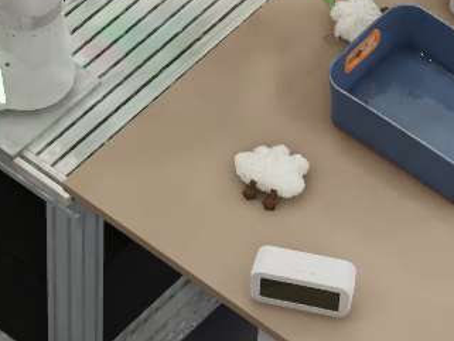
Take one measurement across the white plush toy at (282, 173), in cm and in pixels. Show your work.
Real size ~ 9.1 cm
Endpoints: (246, 183), (309, 166)
Apparent size = sqrt((309 - 246)**2 + (183 - 166)**2) = 65 px
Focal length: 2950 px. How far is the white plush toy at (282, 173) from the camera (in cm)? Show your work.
Distance from the camera = focal length * real size / apparent size = 2950 * 9.1 / 65 = 413.0 cm
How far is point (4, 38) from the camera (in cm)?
422.0
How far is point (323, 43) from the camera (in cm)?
427.1
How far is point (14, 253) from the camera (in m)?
4.621
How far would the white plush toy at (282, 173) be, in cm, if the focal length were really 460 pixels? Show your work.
Distance from the camera = focal length * real size / apparent size = 460 * 9.1 / 65 = 64.4 cm
